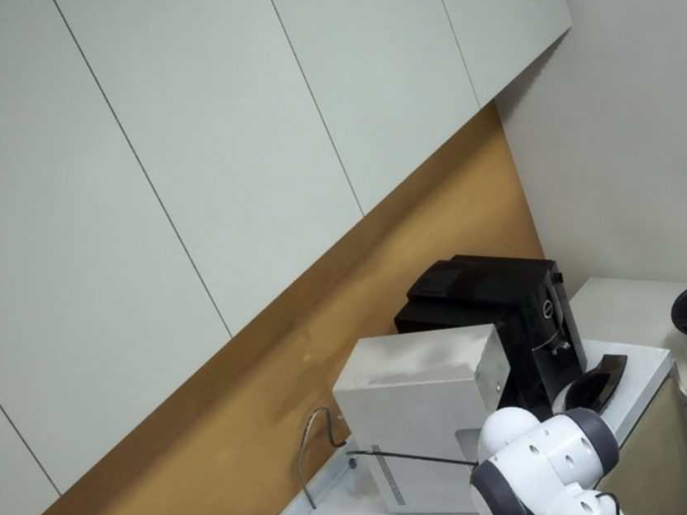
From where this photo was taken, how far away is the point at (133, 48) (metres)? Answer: 1.64
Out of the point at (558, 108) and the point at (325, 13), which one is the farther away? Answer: point at (558, 108)
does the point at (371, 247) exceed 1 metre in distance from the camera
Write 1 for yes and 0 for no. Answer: 1
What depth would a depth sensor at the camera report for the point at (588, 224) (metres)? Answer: 2.94
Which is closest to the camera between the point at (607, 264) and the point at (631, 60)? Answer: point at (631, 60)
